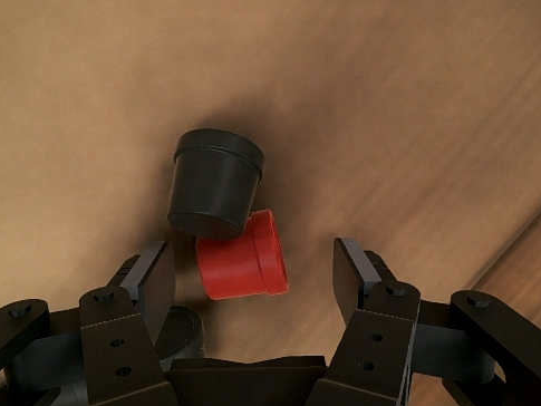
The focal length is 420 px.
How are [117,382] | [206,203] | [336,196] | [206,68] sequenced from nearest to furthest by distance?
[117,382] → [206,203] → [206,68] → [336,196]

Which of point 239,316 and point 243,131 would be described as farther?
point 239,316

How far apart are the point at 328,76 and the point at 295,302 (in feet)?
0.301

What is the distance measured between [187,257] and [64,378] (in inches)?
2.63

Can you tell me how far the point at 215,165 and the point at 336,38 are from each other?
66 millimetres

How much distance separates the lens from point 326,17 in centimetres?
14.6

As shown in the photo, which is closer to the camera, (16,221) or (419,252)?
(16,221)

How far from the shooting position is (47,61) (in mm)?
136

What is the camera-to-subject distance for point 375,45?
15.2cm

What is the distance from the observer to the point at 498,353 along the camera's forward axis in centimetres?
8.8

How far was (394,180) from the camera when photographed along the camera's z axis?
0.168 m

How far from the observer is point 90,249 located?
0.513ft

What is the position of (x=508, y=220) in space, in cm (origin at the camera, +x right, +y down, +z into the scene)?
(10.2, 0.7, 18.3)

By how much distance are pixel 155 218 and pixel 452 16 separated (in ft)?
0.433

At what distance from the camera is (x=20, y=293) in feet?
0.514

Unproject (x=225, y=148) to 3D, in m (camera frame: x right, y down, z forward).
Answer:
(-0.013, -0.016, 0.125)

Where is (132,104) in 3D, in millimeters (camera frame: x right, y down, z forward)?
(-48, -34, 144)

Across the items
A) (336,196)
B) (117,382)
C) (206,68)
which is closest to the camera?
(117,382)

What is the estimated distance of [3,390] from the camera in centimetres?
10.3

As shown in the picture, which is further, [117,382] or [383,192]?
[383,192]

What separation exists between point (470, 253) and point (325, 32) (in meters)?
0.112

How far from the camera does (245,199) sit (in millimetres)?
129
